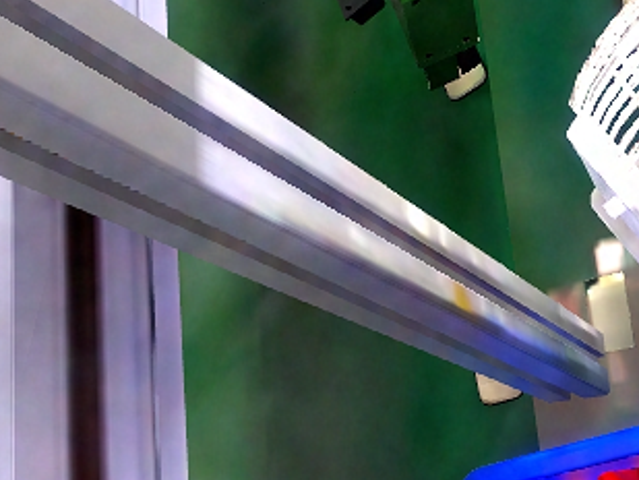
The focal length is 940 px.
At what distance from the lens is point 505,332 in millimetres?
512

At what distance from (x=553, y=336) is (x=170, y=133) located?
37.4 cm

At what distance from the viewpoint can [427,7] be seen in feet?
2.021

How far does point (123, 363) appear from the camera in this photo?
331 millimetres

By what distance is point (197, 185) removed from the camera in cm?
30.1

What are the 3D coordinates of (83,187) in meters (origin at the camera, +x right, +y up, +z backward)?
(-0.074, 0.016, -0.295)

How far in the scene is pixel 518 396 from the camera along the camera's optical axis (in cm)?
71.0

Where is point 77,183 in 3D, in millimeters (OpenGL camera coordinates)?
(-75, 17, -292)

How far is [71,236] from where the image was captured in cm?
32.7

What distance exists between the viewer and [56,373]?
0.303 m

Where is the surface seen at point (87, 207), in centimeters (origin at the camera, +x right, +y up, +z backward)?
(-7.7, 1.0, -31.1)

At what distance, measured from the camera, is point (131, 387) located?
1.085 ft

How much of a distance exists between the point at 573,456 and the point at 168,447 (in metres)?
0.268

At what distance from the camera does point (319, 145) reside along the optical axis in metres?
0.375
